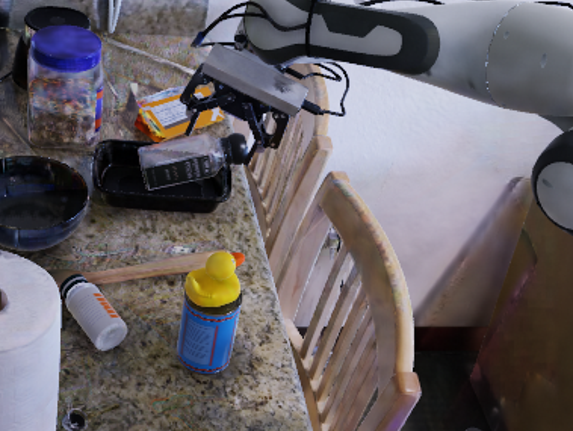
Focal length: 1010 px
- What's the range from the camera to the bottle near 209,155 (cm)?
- About 159cm
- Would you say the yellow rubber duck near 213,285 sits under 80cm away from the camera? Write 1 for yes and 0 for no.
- 0
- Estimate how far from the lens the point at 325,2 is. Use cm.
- About 110cm
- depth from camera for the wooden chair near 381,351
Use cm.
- About 138cm
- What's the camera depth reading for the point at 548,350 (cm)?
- About 237cm
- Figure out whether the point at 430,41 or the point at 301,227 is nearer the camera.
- The point at 430,41
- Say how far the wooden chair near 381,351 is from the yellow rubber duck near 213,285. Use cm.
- About 27cm
